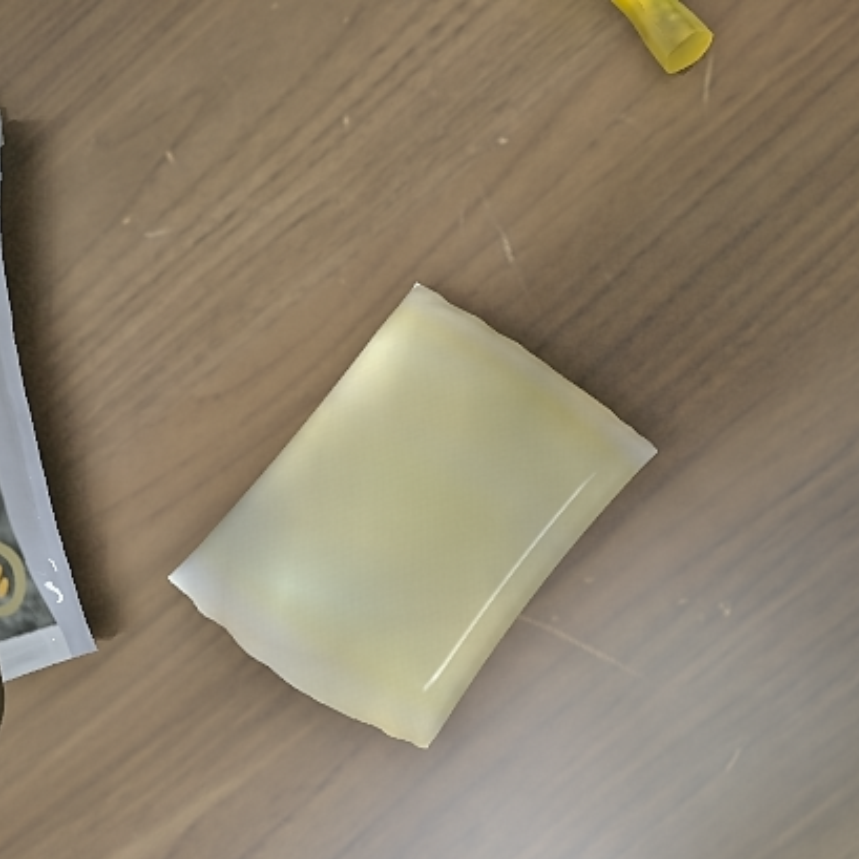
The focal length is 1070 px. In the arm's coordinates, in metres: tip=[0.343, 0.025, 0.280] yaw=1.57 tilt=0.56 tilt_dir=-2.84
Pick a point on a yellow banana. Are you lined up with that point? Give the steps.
Yellow banana: at (671, 28)
Spot straight below the gripper: (592, 609)
Offset right in the image ≈ 0.023 m
Offset up in the image ≈ 0.144 m
Image right, in the arm's axes = (cos(yaw), sin(yaw)) = (cos(1.57), sin(1.57)) = (0.001, 1.000)
Image up, in the arm's axes = (-sin(yaw), cos(yaw)) = (-1.000, 0.001)
Move = offset right · image right + offset up · image up = 0.023 · (0.001, 1.000) + 0.144 · (-1.000, 0.001) = (-0.144, 0.023) m
Goal = tip + move = (0.343, 0.025) + (-0.144, 0.023) = (0.199, 0.048) m
Length of the move = √((-0.144)² + 0.023²) = 0.146 m
Lined up (within 0.02 m)? 0.146 ≥ 0.02, so no
